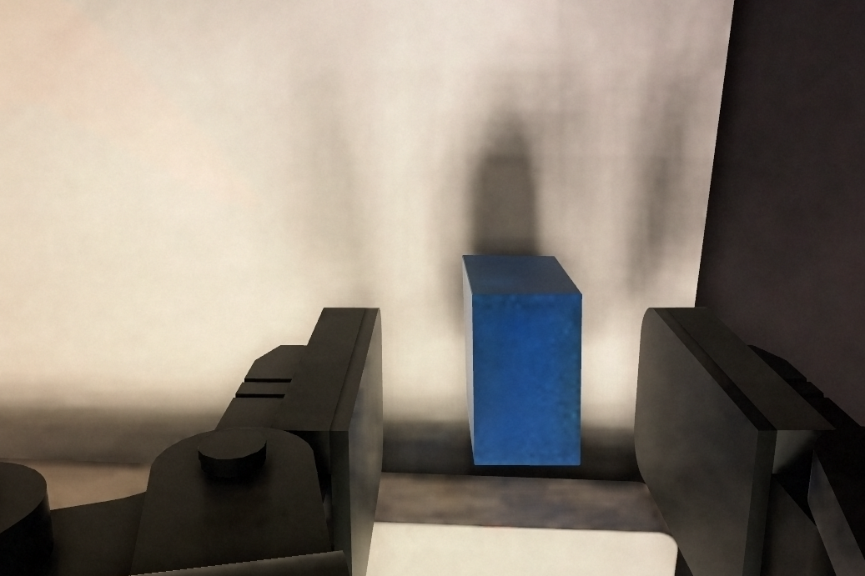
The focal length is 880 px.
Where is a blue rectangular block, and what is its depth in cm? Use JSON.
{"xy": [529, 318], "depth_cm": 9.8}
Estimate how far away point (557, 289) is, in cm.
9.9
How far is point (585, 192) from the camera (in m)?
0.120
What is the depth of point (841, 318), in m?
0.131
